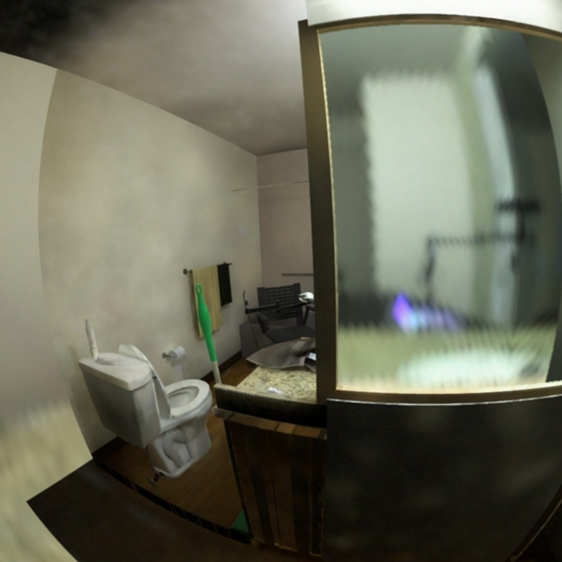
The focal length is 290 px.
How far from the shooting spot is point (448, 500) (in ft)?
1.812

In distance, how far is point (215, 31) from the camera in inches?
41.30

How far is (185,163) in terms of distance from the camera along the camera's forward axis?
2233mm

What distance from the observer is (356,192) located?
0.561m

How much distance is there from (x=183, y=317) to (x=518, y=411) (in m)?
2.286

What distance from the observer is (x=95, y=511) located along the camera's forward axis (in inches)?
37.25

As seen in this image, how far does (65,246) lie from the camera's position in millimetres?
1279

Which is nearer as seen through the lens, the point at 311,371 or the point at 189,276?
the point at 311,371

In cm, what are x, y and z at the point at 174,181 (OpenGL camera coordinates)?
(-87.5, 80.2, -212.0)

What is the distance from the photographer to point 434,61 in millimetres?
438

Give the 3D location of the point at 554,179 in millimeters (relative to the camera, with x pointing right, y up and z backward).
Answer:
(587, 214, -385)

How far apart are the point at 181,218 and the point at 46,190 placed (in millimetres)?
1204

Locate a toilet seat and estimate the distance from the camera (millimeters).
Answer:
[203,390], 1650 millimeters

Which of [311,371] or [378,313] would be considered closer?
[378,313]

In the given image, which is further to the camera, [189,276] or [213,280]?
[213,280]

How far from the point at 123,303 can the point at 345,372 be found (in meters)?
1.603

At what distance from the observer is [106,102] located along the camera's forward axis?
1383 mm

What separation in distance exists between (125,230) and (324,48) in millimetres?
1658
